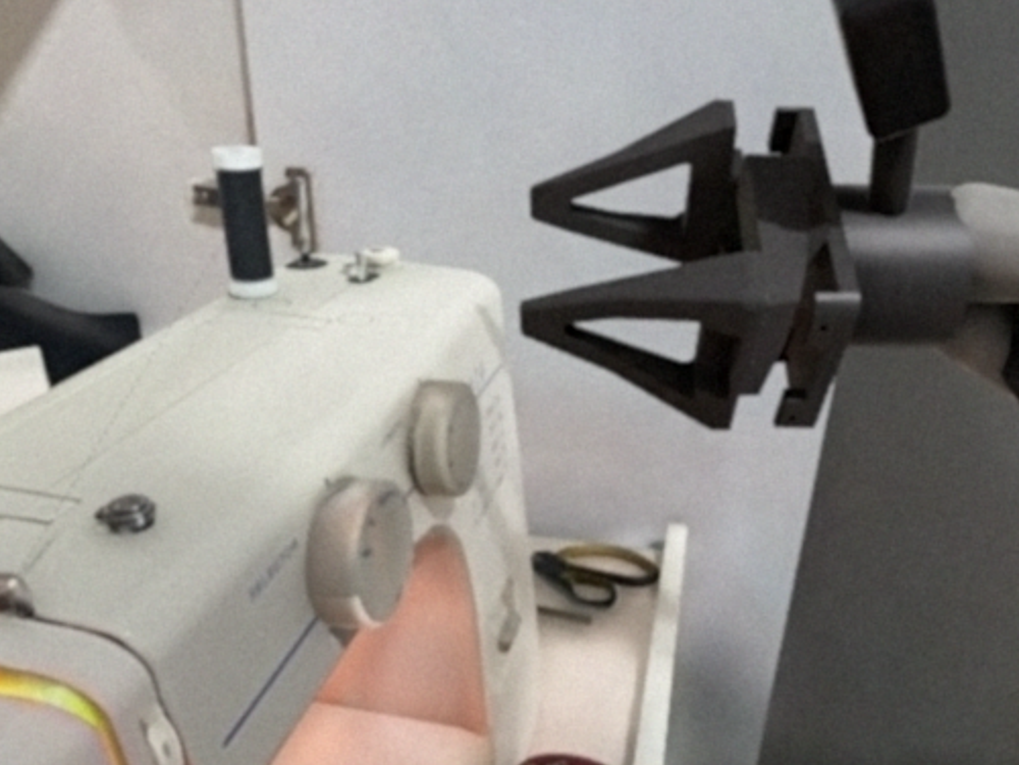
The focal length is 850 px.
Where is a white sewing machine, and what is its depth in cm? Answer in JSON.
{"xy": [23, 725], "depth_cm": 14.9}
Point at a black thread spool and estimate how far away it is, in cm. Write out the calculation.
Position in the image: (253, 231)
Edges: (235, 147), (252, 297)
Span in the image = √((252 - 235)² + (297 - 147)²) = 151 px
Actual span ≈ 5.8 cm
Depth = focal length × actual span / span in the image = 850 × 5.8 / 151 = 32.6 cm
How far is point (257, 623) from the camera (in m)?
0.21
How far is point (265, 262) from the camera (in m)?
0.34
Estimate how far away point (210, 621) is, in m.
0.19
